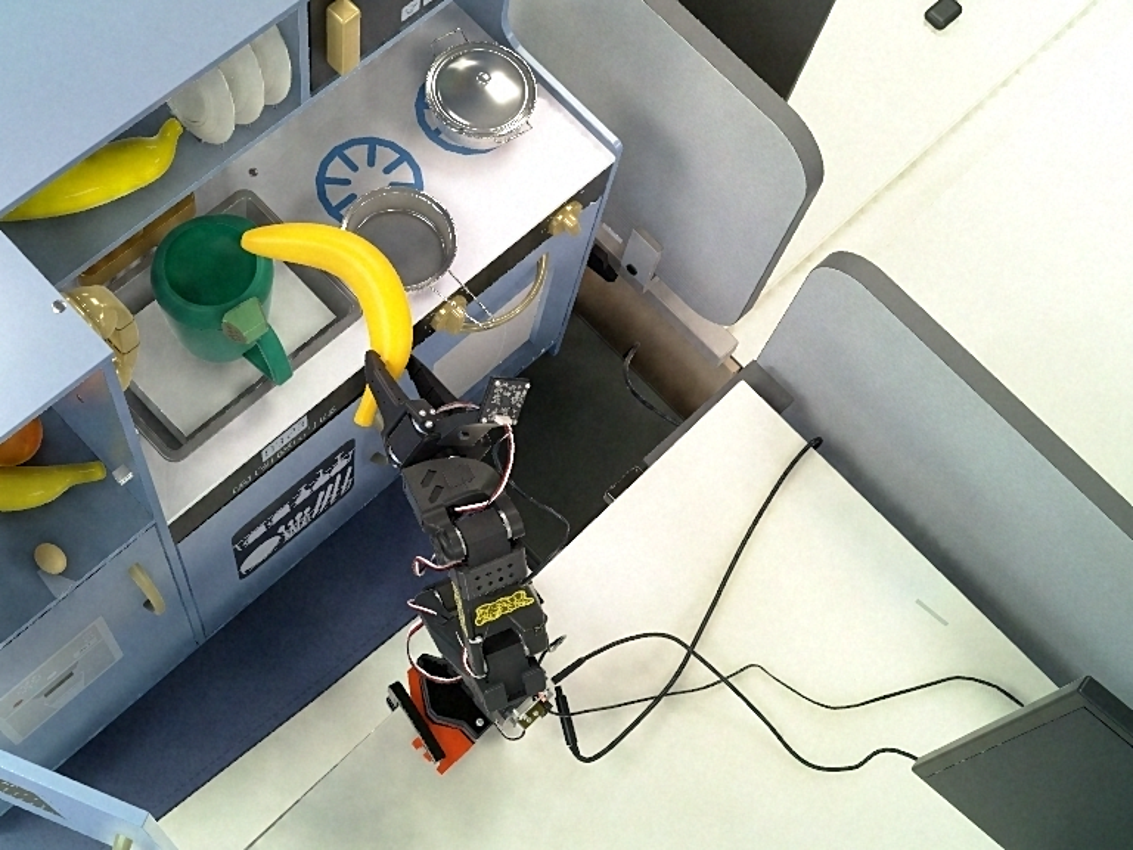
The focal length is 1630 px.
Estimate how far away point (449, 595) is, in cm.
132.7
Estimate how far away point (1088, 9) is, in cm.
221.1
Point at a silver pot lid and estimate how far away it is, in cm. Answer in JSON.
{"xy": [486, 105], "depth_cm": 143.5}
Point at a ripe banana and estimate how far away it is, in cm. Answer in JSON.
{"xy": [371, 279], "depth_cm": 120.3}
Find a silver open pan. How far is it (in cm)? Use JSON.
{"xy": [410, 236], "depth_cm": 142.4}
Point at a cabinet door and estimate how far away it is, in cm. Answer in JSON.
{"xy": [112, 636], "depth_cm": 143.2}
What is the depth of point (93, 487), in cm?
128.3
